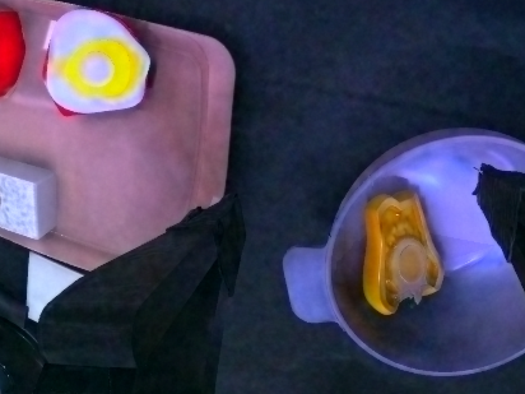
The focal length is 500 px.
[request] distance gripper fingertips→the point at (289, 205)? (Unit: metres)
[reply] 0.117
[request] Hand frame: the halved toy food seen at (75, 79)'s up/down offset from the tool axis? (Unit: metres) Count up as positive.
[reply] 0.003
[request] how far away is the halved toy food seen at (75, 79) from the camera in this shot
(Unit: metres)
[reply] 0.217
